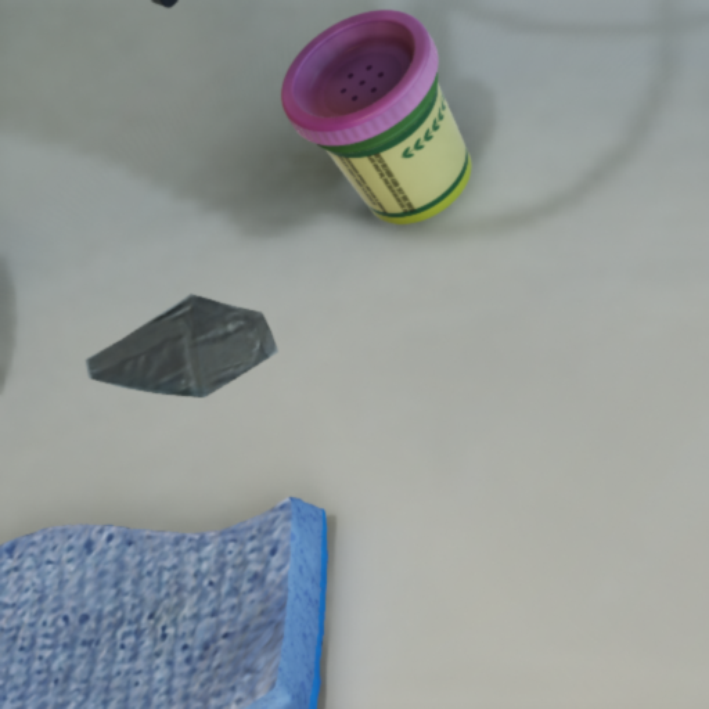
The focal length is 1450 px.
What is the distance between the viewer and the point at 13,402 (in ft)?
1.70

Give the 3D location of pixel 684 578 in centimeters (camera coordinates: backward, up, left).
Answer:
(-36.9, -5.7, -8.4)

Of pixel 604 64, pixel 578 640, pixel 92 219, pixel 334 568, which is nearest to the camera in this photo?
pixel 578 640

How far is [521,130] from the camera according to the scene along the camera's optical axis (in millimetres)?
488

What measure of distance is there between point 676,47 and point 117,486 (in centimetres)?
23.3

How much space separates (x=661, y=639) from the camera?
36.2cm

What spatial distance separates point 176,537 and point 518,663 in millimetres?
107

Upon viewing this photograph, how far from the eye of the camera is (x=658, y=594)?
0.37 meters

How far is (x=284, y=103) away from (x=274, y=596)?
15.9 cm

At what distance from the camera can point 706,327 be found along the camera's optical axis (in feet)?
1.35

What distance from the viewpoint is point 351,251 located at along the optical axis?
48.9 centimetres

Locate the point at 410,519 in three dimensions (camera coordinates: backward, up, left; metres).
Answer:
(-0.415, -0.047, -0.016)

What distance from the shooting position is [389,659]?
391mm

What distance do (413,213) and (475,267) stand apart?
0.106 ft

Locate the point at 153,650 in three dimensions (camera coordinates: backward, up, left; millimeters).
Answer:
(-403, -82, 56)

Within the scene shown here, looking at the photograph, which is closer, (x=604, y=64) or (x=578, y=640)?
(x=578, y=640)

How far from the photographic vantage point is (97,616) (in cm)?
41.8

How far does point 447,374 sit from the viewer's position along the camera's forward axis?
17.33 inches

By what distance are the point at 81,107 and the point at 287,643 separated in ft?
0.99

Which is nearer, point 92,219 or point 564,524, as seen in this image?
point 564,524

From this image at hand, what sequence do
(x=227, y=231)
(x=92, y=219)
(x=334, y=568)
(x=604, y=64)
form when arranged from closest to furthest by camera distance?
(x=334, y=568), (x=604, y=64), (x=227, y=231), (x=92, y=219)

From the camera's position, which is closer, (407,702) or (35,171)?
(407,702)

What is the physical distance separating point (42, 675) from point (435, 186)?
19.5 centimetres
